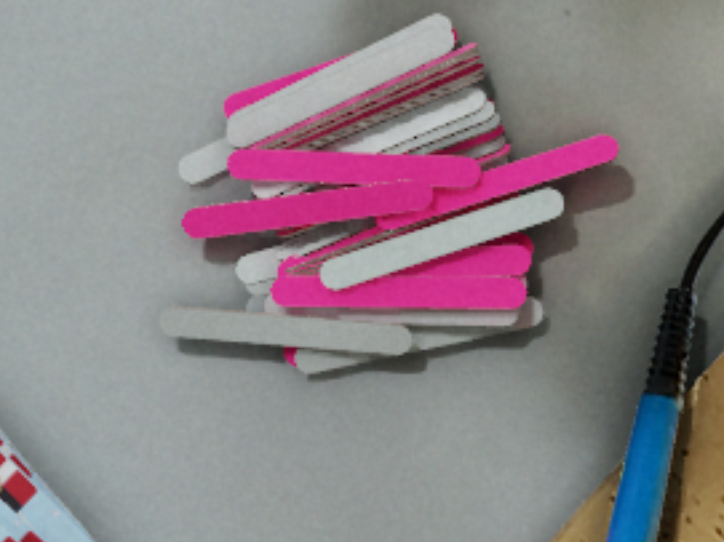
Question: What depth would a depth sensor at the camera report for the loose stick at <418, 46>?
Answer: The camera is 44.8cm from the loose stick at <418, 46>.

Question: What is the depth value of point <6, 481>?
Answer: Looks like 43.2cm.

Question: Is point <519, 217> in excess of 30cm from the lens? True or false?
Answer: true

